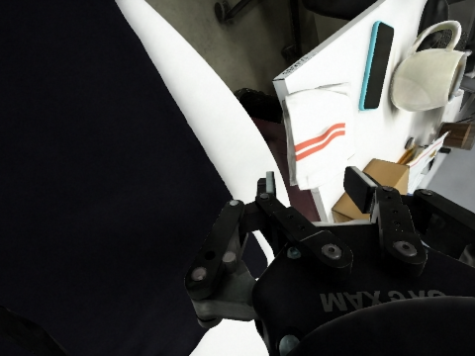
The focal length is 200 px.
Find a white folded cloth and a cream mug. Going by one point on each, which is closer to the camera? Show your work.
White folded cloth: pixel (327, 141), depth ~ 30.4 cm
Cream mug: pixel (428, 68), depth ~ 36.9 cm
Comparison: 30.4 < 36.9
Closer to the camera: white folded cloth
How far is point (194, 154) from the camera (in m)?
0.19
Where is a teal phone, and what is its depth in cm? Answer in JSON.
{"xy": [382, 40], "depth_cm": 34.4}
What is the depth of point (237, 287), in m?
0.08
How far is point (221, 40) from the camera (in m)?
0.89
